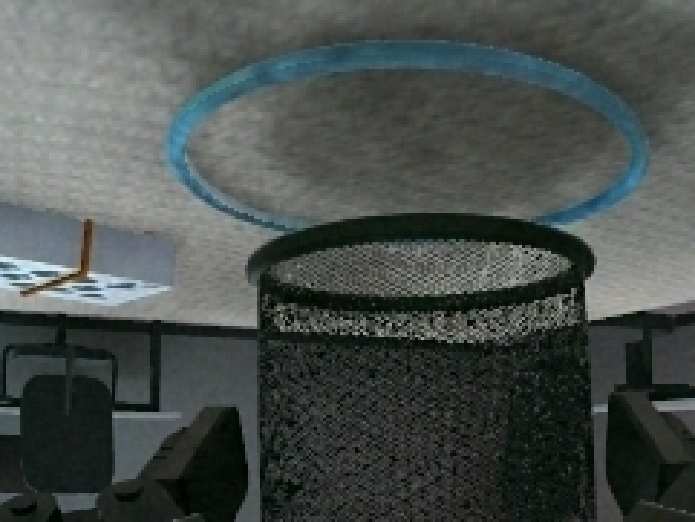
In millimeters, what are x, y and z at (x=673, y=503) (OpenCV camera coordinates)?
(48, 35, 88)

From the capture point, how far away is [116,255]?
23.9 cm

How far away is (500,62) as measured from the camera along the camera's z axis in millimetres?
122

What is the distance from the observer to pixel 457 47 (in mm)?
121

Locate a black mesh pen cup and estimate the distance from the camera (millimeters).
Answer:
(315,243), 139 millimeters

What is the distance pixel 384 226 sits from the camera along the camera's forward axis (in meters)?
0.132

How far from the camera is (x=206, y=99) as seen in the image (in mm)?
139

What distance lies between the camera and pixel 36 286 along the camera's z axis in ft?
0.822

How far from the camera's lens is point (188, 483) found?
0.372 ft

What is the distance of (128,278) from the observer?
0.241m

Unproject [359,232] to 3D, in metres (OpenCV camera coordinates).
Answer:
(0.002, -0.006, 0.134)

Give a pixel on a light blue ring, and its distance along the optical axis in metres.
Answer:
(422,59), 0.121 metres

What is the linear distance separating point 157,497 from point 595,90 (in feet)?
0.370
